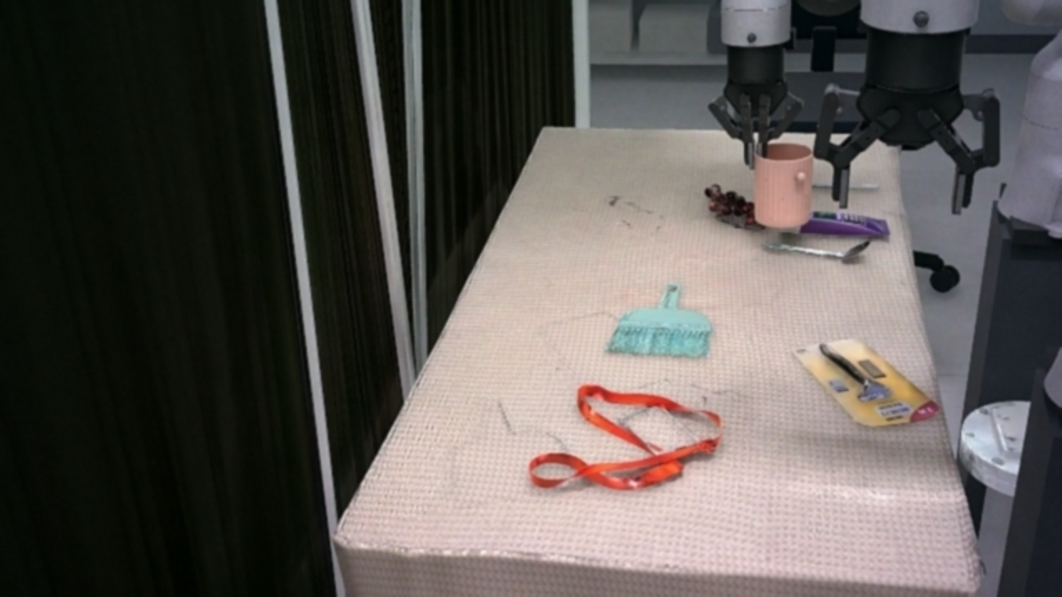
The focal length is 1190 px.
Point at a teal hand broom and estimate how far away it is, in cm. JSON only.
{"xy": [676, 332], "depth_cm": 147.2}
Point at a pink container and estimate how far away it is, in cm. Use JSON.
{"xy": [784, 163], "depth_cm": 157.5}
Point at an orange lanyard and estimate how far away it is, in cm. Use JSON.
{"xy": [668, 448], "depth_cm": 124.3}
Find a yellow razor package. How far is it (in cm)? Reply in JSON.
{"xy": [881, 383], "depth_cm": 132.1}
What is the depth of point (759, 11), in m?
1.502
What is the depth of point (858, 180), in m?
1.885
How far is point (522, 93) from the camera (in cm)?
238.0
